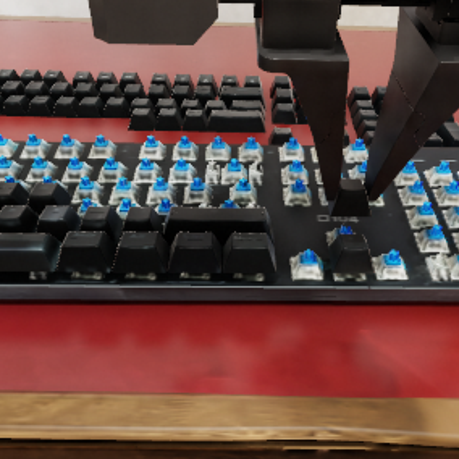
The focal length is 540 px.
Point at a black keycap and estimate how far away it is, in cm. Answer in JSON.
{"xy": [139, 254], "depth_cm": 22.8}
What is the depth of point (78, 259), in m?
0.229
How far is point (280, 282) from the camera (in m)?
0.240
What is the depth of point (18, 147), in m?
0.314
